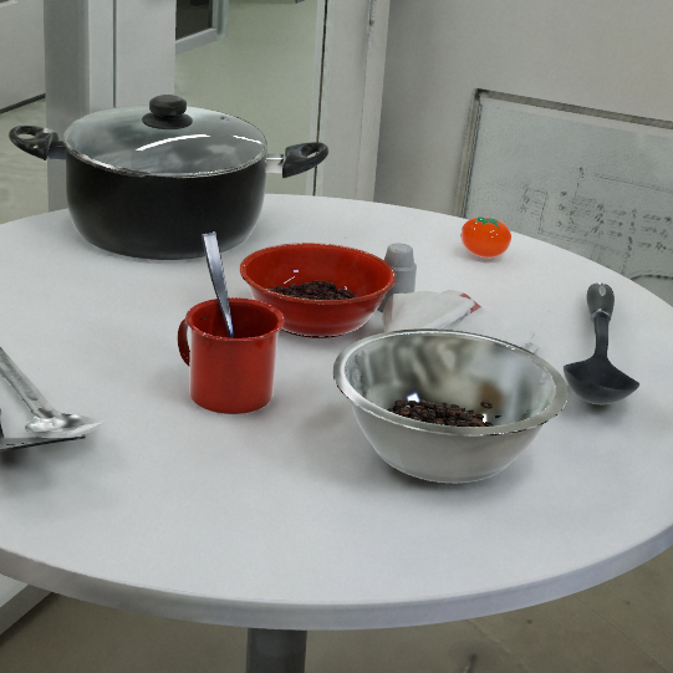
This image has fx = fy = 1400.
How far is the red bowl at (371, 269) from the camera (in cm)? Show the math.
Actual size: about 14.0 cm
Edge pixels: (250, 290), (387, 290)
Size in the image = 387 - 250 = 137 px
Distance from the camera = focal length * actual size / size in the image = 1400 * 14.0 / 137 = 143.1 cm
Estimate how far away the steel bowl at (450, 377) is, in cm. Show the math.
Actual size: about 17.8 cm
Edge pixels: (352, 405), (564, 405)
Size in the image = 564 - 352 = 212 px
Distance from the camera = focal length * actual size / size in the image = 1400 * 17.8 / 212 = 117.5 cm
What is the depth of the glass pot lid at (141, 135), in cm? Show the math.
Actual size: about 24.1 cm
Edge pixels: (63, 135), (264, 135)
Size in the image = 264 - 63 = 201 px
Distance from the camera = focal length * actual size / size in the image = 1400 * 24.1 / 201 = 167.9 cm
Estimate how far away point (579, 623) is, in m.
2.232
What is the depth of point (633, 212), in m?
2.789
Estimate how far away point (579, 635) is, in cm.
220.6
